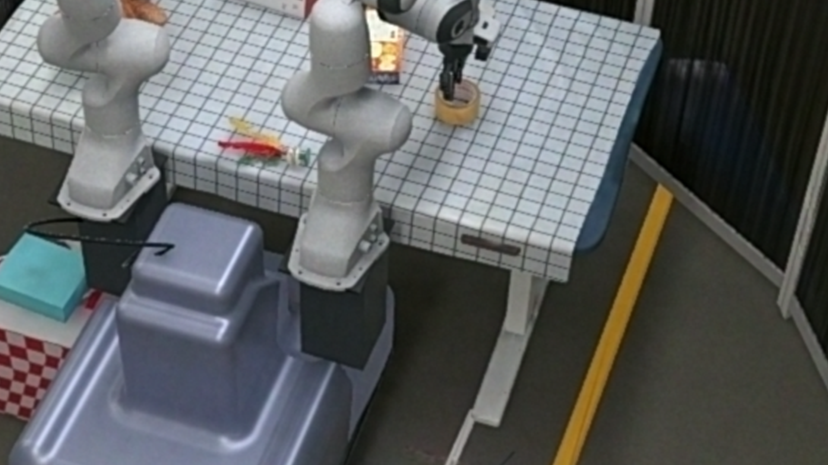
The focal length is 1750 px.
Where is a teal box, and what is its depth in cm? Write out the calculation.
Location: (41, 263)
Opposite edges: (1, 262), (86, 293)
Size in pixels = √((86 − 1)² + (293 − 262)²) = 90 px
Real size ≈ 19.8 cm
Distance = focal length × real size ÷ size in pixels = 1750 × 19.8 ÷ 90 = 385.0 cm
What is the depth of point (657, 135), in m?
4.509
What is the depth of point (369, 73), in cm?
314.5
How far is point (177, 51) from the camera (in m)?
3.868
